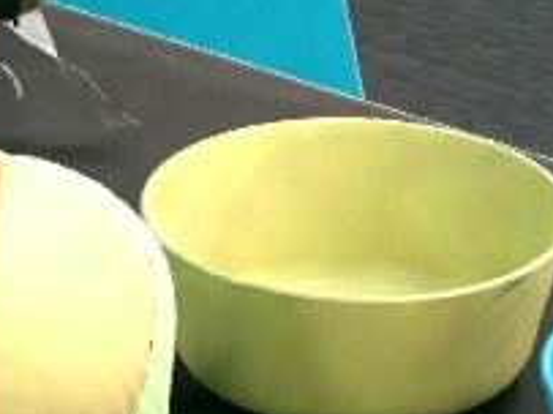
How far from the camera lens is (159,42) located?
1.707m

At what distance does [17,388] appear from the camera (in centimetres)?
132.1

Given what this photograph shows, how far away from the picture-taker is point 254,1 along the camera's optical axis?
2285 millimetres

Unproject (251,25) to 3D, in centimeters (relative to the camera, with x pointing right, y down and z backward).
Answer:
(-1.0, -7.5, -228.4)

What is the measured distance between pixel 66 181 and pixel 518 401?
18.2cm

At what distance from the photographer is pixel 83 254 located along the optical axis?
4.399 feet

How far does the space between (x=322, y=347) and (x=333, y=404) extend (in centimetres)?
1.9

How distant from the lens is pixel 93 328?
1.334 metres

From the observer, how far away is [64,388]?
1326 millimetres

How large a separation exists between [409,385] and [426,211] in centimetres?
9.5

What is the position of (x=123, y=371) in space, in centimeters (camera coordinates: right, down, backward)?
(-3.7, 4.0, -134.0)

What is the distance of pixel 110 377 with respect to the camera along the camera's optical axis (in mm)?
1336

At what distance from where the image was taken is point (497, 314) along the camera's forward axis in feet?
4.762

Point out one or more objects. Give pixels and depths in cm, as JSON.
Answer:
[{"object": "yellow bowl", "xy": [412, 224], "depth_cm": 153.7}]

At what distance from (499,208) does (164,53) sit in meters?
0.208
